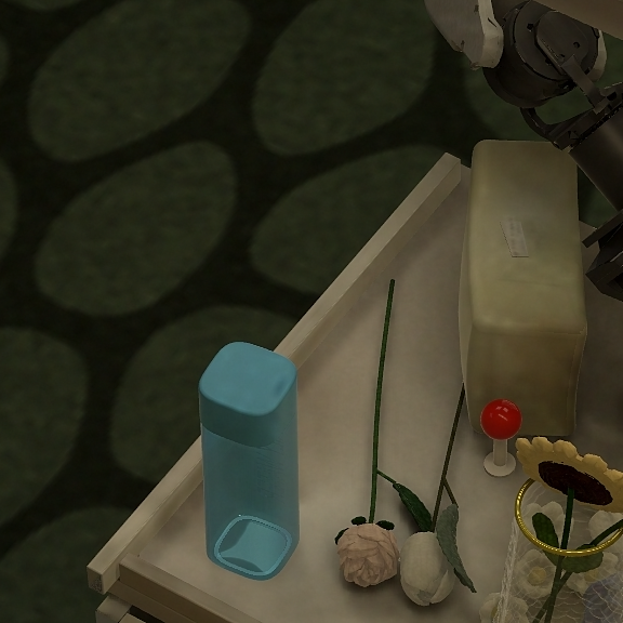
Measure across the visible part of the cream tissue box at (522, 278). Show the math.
True span: about 22.2 cm
Edge pixels: (522, 140), (522, 434)
Span in the image = 434 - 140 = 294 px
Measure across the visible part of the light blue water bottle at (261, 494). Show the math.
True span: about 7.0 cm
Edge pixels: (203, 497), (298, 493)
Span in the image = sqrt((298 - 203)^2 + (497 - 493)^2) = 95 px
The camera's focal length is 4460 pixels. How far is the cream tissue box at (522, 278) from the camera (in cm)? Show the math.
Distance = focal length * true span / span in the image = 4460 * 22.2 / 294 = 336.8 cm
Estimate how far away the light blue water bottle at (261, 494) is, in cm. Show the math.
Distance = focal length * true span / span in the image = 4460 * 7.0 / 95 = 328.6 cm
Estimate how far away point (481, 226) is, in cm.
330.8
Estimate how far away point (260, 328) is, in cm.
457.6
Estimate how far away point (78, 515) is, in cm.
443.4
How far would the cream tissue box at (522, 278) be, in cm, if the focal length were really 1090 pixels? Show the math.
Distance = focal length * true span / span in the image = 1090 * 22.2 / 294 = 82.3 cm
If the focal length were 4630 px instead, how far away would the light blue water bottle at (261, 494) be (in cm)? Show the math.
Distance = focal length * true span / span in the image = 4630 * 7.0 / 95 = 341.2 cm
